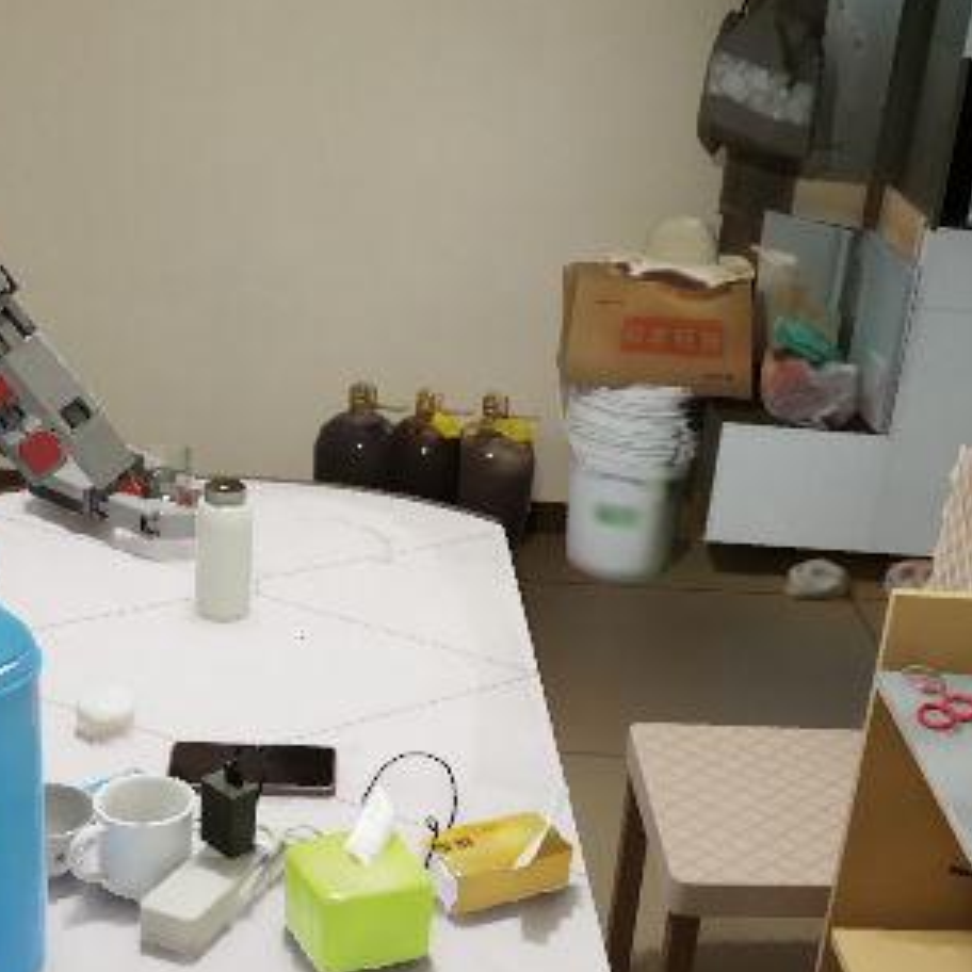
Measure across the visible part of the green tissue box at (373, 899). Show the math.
Real size ≈ 13.7 cm
Opposite edges: (284, 908), (434, 894)
Apparent size = √((434 - 284)² + (908 - 894)²) = 151 px
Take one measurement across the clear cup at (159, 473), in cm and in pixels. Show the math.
Real size ≈ 7.9 cm
Opposite edges: (159, 444), (159, 507)
Apparent size = 507 - 444 = 63 px
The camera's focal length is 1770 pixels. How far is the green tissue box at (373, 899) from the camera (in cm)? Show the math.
Distance = focal length · real size / apparent size = 1770 · 13.7 / 151 = 160.6 cm
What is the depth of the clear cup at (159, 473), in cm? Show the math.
Distance = focal length · real size / apparent size = 1770 · 7.9 / 63 = 222.0 cm
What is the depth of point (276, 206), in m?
3.95
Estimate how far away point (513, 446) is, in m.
4.10
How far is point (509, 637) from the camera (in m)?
2.16
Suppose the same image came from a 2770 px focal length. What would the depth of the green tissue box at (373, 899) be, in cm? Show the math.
Distance = focal length · real size / apparent size = 2770 · 13.7 / 151 = 251.3 cm
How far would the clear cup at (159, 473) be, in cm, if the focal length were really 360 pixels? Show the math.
Distance = focal length · real size / apparent size = 360 · 7.9 / 63 = 45.1 cm
